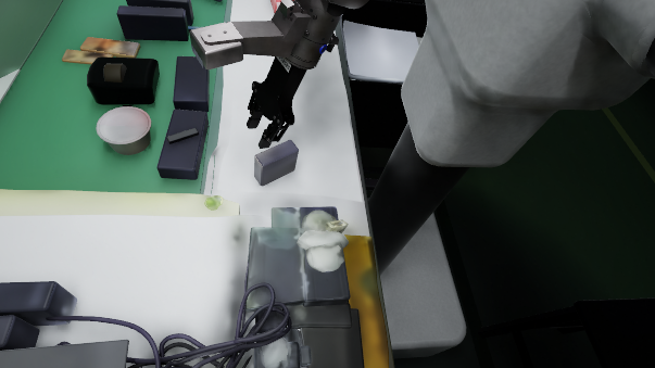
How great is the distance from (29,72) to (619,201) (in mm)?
2292

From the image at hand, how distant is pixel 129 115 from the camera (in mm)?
626

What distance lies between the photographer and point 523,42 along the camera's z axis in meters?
0.32

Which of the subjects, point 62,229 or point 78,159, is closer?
point 62,229

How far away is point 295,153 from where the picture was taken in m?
0.61

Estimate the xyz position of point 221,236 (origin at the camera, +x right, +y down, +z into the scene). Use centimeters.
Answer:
(-15.8, 7.7, 53.1)

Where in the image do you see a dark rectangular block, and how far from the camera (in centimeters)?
[175, 159], 60.0 centimeters

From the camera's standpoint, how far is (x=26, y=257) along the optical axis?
468 mm

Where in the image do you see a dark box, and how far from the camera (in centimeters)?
(319, 276), 49.0 centimeters

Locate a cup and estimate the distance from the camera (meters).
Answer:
[117, 125], 0.610 meters

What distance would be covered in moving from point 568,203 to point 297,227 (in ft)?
5.46

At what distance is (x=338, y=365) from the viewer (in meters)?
0.46

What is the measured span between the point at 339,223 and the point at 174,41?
0.60 meters

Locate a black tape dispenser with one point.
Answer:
(120, 86)

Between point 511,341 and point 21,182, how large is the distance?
146.6cm

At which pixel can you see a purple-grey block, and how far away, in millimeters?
(284, 165), 618 millimeters

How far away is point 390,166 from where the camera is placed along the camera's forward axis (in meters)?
0.68

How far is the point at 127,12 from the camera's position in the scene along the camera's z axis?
0.75m

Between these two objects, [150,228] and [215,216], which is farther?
[215,216]

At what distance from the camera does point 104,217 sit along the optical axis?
515mm

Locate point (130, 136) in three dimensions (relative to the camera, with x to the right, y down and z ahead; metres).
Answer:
(-0.335, -0.081, 0.603)

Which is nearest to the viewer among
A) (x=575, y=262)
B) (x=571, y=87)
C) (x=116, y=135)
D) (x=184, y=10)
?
(x=571, y=87)
